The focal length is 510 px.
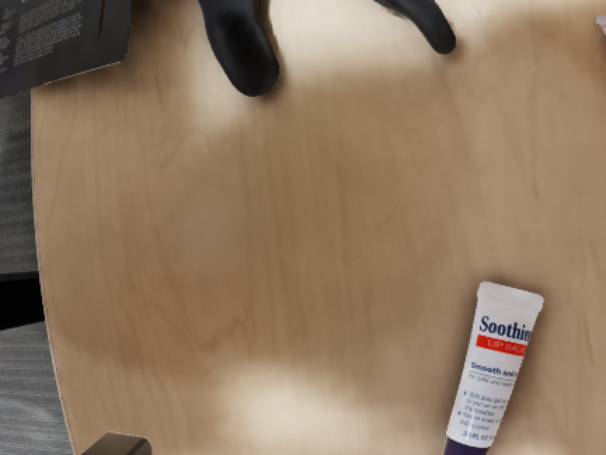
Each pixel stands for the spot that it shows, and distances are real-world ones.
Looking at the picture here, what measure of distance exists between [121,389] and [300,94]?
0.504 ft

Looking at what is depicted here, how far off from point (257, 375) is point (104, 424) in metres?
0.083

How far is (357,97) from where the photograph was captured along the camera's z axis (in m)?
0.201

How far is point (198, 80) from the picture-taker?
0.213 metres

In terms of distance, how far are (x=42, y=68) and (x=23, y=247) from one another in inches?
40.59

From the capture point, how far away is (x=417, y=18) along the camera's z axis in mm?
180

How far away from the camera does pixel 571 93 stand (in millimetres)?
185

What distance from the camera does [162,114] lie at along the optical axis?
0.215 m

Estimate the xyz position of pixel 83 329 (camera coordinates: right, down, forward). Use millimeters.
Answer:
(-102, 49, 220)

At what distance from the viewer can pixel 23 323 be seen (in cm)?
75.1

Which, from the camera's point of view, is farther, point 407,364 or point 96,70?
point 96,70

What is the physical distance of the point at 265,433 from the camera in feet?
0.672

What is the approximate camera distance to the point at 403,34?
0.649 feet

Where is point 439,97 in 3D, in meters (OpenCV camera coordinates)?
(0.055, -0.052, 0.195)

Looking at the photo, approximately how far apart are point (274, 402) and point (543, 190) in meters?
0.140

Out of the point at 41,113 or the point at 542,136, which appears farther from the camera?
the point at 41,113

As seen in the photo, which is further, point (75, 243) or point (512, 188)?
point (75, 243)
